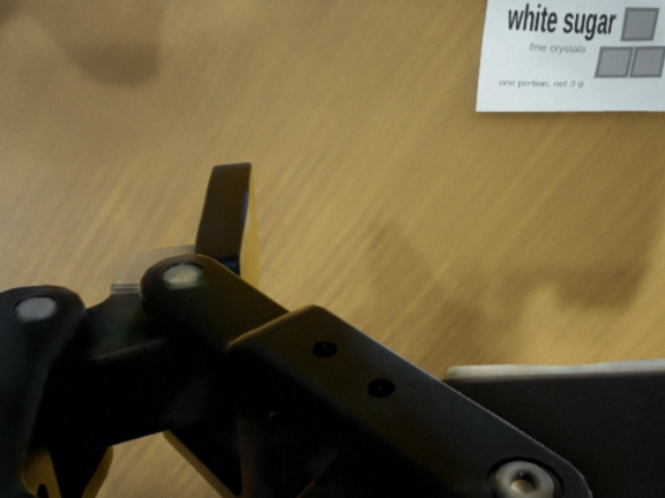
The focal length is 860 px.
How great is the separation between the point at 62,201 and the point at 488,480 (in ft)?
0.617

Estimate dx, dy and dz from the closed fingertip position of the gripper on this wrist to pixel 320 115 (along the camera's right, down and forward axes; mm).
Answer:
(-30, -21, 61)

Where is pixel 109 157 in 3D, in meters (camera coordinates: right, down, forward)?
(-0.061, -0.025, 0.234)

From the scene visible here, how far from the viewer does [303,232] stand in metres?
0.249

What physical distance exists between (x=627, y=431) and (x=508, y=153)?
159 millimetres

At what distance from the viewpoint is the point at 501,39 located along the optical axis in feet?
0.735

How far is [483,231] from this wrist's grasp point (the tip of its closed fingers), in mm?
84

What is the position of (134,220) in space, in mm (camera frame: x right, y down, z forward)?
(-56, -8, 244)

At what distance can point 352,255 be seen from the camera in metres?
0.254

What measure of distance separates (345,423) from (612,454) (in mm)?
28

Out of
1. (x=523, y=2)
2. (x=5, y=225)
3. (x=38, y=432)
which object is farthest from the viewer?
(x=5, y=225)

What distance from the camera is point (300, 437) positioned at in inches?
3.99

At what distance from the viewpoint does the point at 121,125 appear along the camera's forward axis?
0.754ft

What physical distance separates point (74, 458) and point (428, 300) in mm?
160

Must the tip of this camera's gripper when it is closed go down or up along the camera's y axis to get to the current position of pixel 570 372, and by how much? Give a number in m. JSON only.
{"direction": "down", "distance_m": 0.029}

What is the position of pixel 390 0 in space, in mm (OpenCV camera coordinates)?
(15, -63, 219)

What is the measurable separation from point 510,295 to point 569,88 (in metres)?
0.067

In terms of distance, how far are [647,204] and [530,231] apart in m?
0.034

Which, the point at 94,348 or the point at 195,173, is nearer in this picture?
the point at 94,348

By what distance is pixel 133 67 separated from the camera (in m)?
0.223

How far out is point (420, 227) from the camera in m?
0.251

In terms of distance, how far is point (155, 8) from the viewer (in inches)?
8.50

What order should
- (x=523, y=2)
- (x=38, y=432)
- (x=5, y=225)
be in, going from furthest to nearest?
(x=5, y=225) > (x=523, y=2) > (x=38, y=432)

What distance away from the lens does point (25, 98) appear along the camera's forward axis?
0.737 ft

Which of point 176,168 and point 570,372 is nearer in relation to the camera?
point 570,372

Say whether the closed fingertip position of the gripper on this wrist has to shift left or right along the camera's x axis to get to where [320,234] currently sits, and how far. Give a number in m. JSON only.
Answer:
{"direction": "left", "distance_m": 0.030}

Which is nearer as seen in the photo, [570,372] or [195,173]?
[570,372]
